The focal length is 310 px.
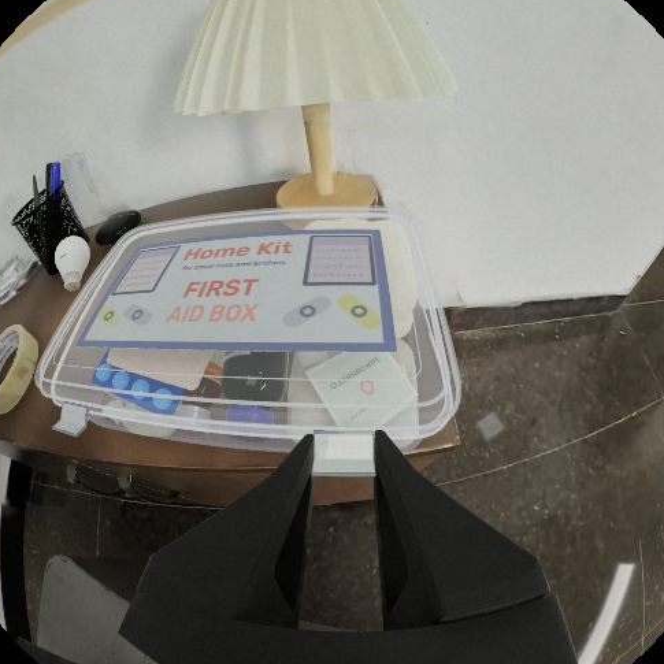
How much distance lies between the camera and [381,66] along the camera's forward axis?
0.117 meters

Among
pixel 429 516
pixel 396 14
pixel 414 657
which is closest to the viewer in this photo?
pixel 414 657

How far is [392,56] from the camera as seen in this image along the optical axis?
0.379ft

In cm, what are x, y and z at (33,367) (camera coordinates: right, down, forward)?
(-28.5, 3.3, 19.0)

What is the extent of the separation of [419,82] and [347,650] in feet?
0.724

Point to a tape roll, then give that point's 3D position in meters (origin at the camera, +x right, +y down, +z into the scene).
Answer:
[28, 362], at (-0.285, 0.027, 0.184)

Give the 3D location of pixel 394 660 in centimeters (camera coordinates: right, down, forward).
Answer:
(0.8, 4.4, 2.3)

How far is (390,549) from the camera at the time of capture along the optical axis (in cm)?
7.5

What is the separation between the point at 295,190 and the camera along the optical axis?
0.286m

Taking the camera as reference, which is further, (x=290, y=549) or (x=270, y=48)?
(x=270, y=48)

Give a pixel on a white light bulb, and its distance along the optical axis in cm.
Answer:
(65, 253), 23.2 cm

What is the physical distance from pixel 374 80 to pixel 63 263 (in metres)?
0.335

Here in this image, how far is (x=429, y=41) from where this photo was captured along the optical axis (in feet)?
0.426

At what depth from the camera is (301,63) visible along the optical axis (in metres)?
0.115

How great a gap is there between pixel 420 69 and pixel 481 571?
0.699 ft

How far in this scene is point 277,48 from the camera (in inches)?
4.29

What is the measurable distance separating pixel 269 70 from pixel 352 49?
0.149 feet

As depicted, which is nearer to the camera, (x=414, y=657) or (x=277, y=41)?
(x=414, y=657)

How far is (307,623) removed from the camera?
302 mm

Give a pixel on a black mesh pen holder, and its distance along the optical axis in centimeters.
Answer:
[86,237], 30.1 centimeters
